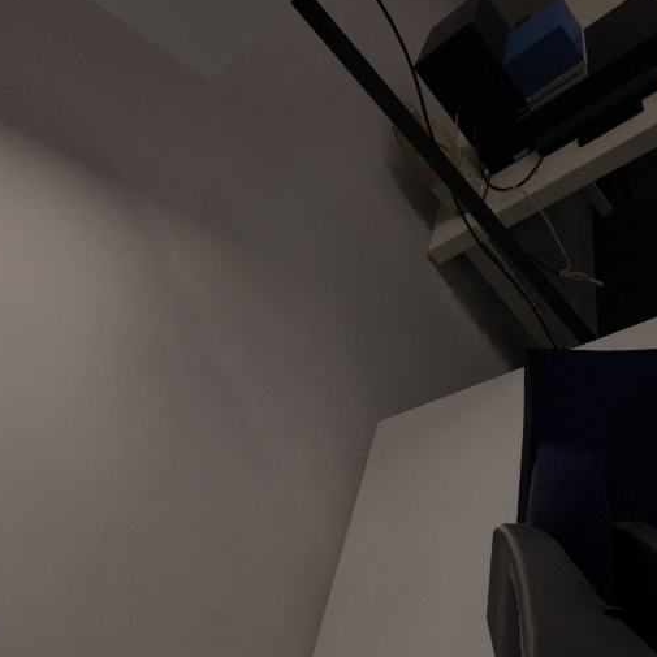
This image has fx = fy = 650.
Subtracting the depth of the point at (103, 511) from that of the point at (295, 605) gives 0.139 m.
Subtracting the depth of the point at (51, 613) from that of the point at (51, 98) gives 0.235 m.
Subtracting the depth of the point at (272, 469) from that of the point at (495, 253) gives 0.507 m.
The actual distance between the point at (295, 605) and the point at (117, 276) is close to 0.460 m.
